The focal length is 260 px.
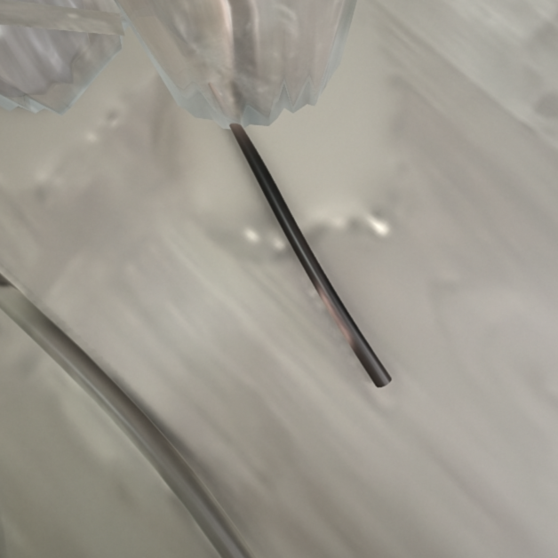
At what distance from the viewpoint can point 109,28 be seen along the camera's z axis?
106mm

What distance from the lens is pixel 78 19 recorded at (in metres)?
0.10

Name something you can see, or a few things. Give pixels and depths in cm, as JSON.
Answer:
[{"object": "short black rod", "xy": [383, 380], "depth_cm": 12.9}]

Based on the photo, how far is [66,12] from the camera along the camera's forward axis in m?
0.10

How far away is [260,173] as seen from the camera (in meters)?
0.14

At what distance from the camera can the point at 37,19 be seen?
0.324 ft

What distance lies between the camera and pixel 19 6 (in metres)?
0.10

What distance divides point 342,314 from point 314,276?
0.081ft

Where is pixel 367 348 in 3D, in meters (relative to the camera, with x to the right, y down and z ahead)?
(0.046, 0.035, 0.131)

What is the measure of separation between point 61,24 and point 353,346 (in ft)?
0.61

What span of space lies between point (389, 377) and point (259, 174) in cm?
12.8

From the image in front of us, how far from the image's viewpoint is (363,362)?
13.1cm

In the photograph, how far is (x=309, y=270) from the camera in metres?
0.14

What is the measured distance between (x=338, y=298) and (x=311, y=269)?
0.81 inches

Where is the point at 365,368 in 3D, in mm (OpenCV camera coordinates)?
(45, 46, 132)
